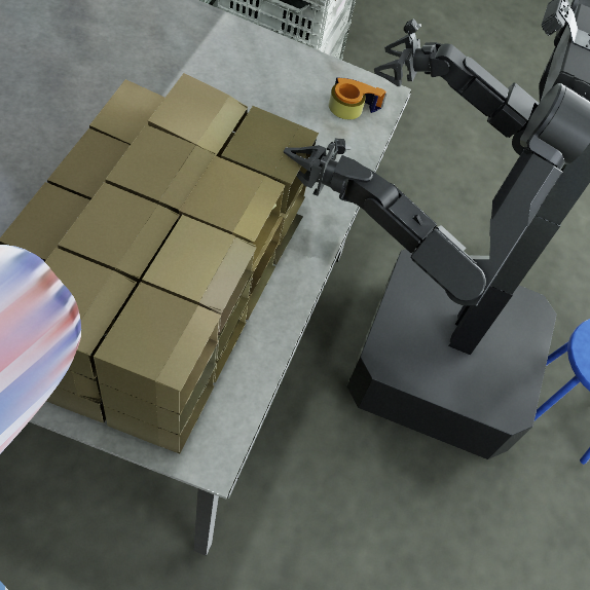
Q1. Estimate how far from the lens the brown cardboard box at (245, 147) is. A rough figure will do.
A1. Around 1.6 metres.

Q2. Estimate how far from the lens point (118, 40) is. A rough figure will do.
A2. Around 2.2 metres.

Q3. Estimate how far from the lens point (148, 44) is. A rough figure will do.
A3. Around 2.2 metres.

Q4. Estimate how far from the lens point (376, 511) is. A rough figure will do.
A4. Around 2.2 metres.

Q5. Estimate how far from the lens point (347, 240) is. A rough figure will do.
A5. Around 2.9 metres.

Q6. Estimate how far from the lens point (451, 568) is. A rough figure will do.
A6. Around 2.1 metres.

